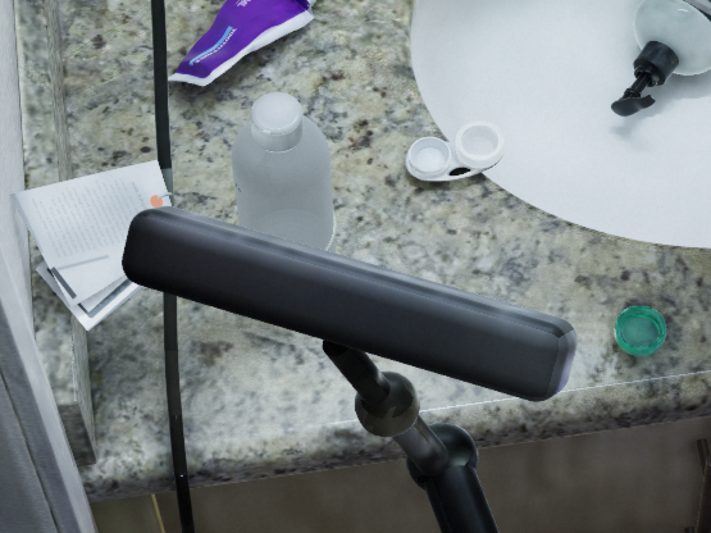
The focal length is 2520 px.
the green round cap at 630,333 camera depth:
1.53 m
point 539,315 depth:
0.93 m
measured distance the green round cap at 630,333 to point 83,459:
0.34 m
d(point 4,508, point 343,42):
0.42 m
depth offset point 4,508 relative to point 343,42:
-0.24 m
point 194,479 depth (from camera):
1.51 m
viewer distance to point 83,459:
1.49 m
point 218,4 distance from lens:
1.67 m
